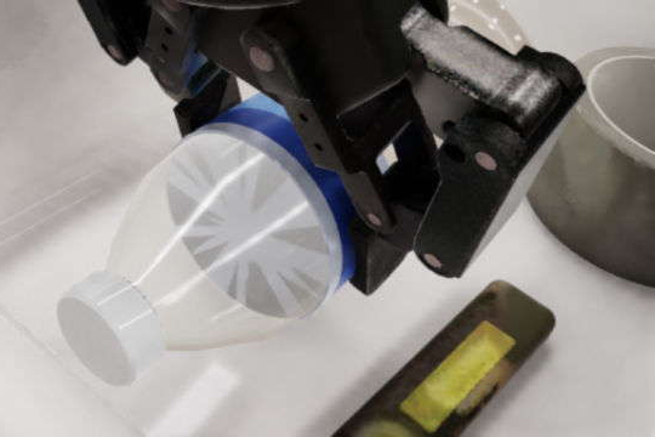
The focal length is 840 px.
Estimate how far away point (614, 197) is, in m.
0.294
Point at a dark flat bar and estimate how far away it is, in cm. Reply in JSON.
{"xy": [445, 407], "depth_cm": 24.0}
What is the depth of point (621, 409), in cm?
26.7
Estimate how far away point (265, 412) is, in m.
0.248
